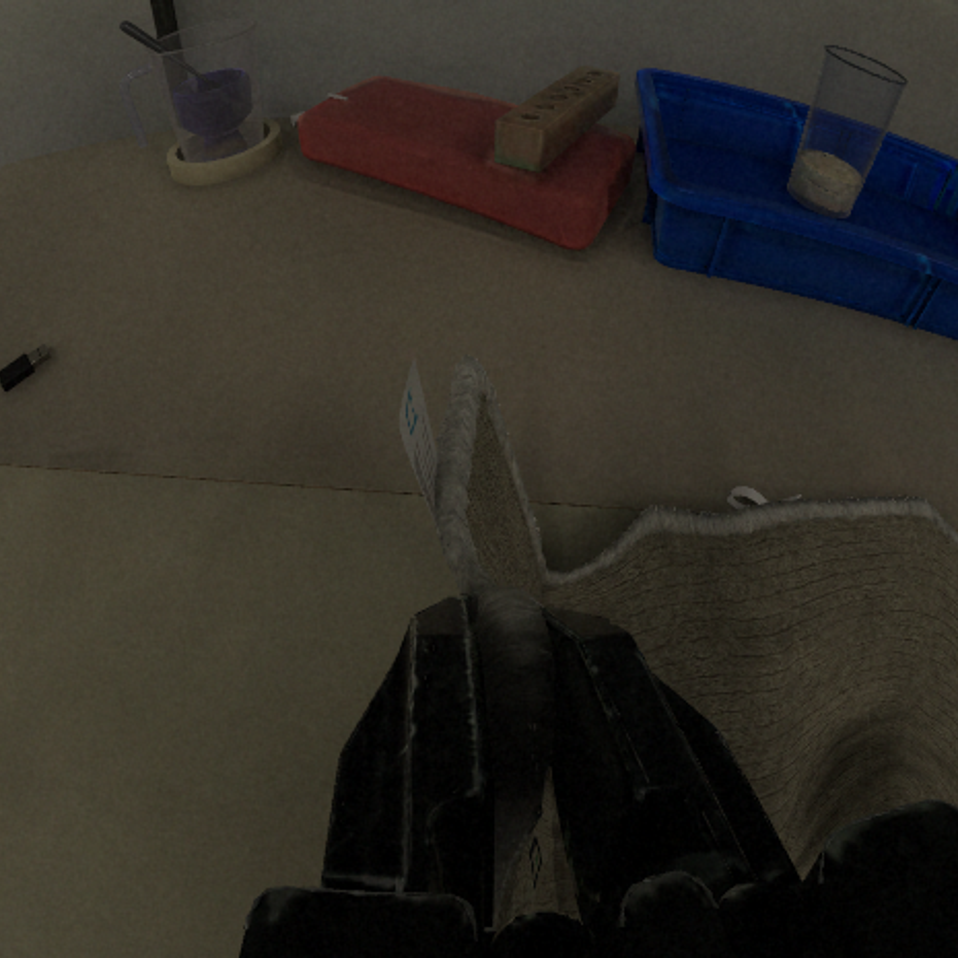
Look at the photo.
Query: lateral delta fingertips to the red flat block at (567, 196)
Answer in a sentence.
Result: In the left-right direction, the red flat block at (567, 196) is displaced from the claw by 6.4 centimeters right.
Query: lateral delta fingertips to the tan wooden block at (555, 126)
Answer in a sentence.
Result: In the left-right direction, the tan wooden block at (555, 126) is displaced from the claw by 6.0 centimeters right.
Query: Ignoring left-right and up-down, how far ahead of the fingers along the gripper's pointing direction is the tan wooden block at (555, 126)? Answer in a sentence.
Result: Moving straight along its axis, the tool tip reaches the level of the tan wooden block at (555, 126) after 29.9 centimeters.
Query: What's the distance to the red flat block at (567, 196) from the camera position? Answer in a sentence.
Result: The distance between the lens and the red flat block at (567, 196) is 33.3 centimeters.
